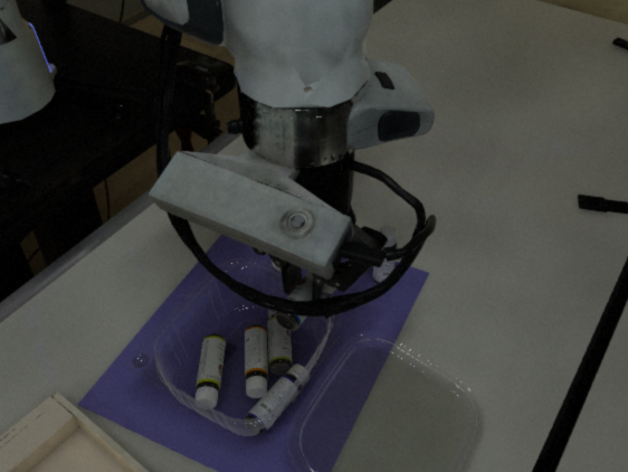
Is the distance from the camera to the spot at pixel x=262, y=301 smaller than the distance from the camera to the spot at pixel x=433, y=330?
yes
Does the small white bottle at x=215, y=366 fall at a range of less than 1000 mm from the camera?
yes
Camera-wise, the spot at pixel x=418, y=13 or the white-labeled bottle at x=259, y=359, which is closer? Reply in plain English.
The white-labeled bottle at x=259, y=359 is in front.
